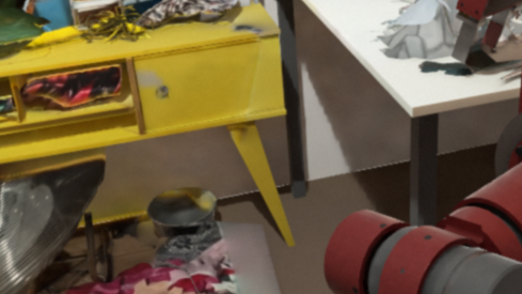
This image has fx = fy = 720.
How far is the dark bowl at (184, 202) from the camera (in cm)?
218.2
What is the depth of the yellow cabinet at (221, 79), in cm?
186.0
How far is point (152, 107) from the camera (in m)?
1.86
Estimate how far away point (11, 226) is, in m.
1.91
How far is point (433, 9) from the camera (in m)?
1.21
